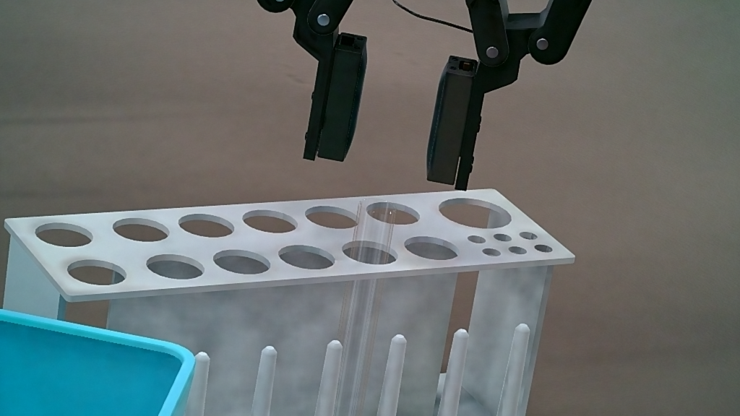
What depth would a depth sensor at the camera report for the spot at x=22, y=367?

Maybe 100 centimeters.

distance from camera to the spot at x=62, y=165?

Looks like 138 centimeters.

Is it the spot at x=682, y=343 or the spot at x=381, y=112 that's farther from the camera?

The spot at x=381, y=112 is further.

